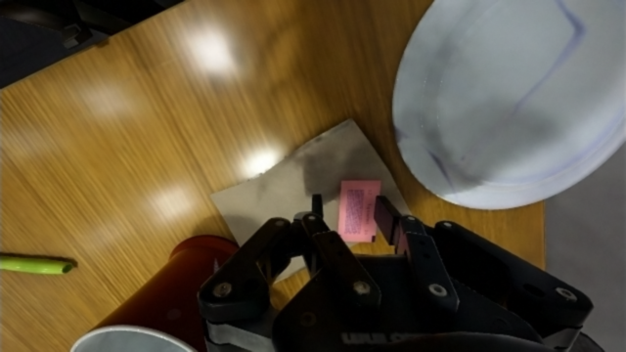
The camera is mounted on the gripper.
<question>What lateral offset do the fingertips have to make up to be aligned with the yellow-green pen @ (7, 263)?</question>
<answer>Left 0.334 m.</answer>
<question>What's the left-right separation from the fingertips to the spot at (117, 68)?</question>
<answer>Left 0.178 m.</answer>
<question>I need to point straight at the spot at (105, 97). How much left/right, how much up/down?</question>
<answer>Left 0.195 m, then up 0.084 m.</answer>
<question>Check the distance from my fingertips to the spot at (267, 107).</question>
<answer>Roughly 0.101 m.</answer>
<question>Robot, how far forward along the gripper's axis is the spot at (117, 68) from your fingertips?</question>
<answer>Roughly 0.022 m.</answer>
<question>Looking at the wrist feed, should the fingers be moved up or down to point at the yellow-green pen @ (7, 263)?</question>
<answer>Down.</answer>
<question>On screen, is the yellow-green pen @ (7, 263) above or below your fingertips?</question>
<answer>Below.</answer>
